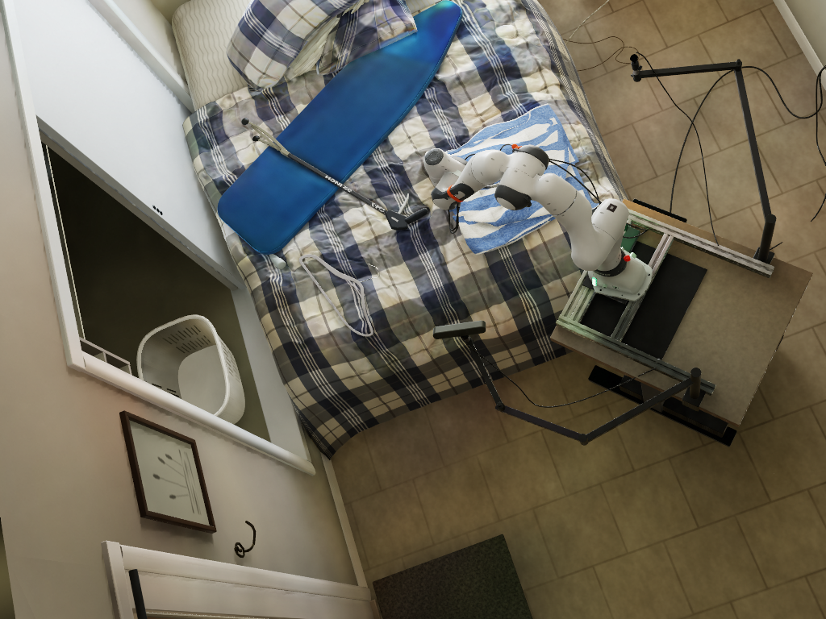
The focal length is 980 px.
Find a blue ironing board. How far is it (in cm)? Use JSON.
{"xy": [398, 84], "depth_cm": 406.2}
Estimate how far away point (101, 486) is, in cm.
236.5
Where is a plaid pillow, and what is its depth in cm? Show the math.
Location: (368, 22)
Edge pixels: (322, 50), (408, 7)
Size in the image = √((408 − 322)² + (50 − 7)²) = 96 px
True size ≈ 40.0 cm
Depth = focal length × true size ÷ size in the image = 980 × 40.0 ÷ 96 = 408.3 cm
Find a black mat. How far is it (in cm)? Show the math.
Location: (649, 323)
Edge pixels: (644, 295), (683, 315)
Size in the image = √((683 − 644)² + (315 − 295)²) = 44 px
True size ≈ 15.3 cm
Depth = focal length × true size ÷ size in the image = 980 × 15.3 ÷ 44 = 340.8 cm
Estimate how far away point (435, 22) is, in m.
4.118
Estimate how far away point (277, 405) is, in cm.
415.0
